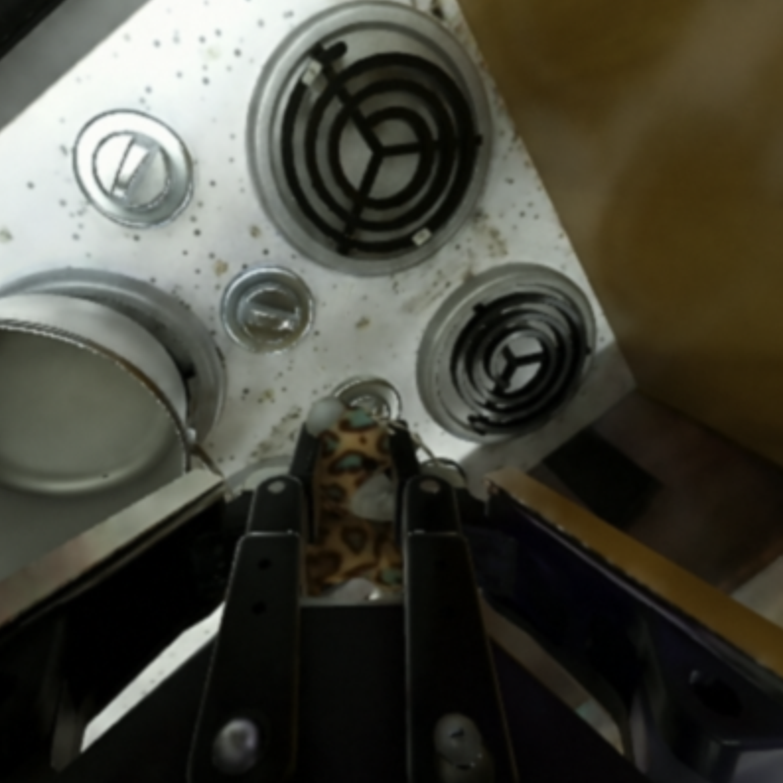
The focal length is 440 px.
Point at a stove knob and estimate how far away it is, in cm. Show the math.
Position in the image: (137, 186)
Edges: (106, 196), (159, 144)
Apparent size = √((159 - 106)² + (196 - 144)²) = 74 px
Real size ≈ 3.5 cm
Depth = focal length · real size / apparent size = 440 · 3.5 / 74 = 20.8 cm
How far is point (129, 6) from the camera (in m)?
0.627
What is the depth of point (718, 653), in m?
0.063
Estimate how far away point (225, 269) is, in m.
0.241
